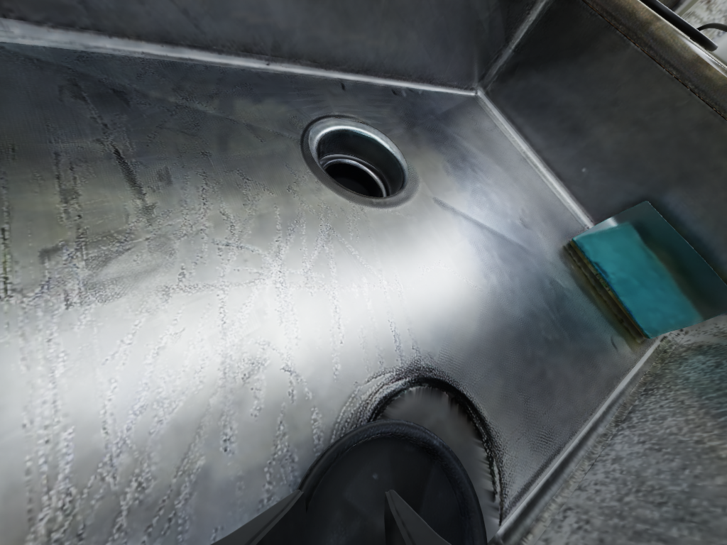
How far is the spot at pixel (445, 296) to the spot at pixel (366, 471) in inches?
5.0 in

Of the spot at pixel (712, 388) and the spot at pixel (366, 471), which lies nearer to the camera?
the spot at pixel (366, 471)

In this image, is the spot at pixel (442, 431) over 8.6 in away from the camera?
nope

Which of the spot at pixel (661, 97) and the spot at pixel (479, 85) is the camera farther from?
the spot at pixel (479, 85)

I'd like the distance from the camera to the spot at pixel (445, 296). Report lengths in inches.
8.1 in

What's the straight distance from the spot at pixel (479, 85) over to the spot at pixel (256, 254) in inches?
16.2 in

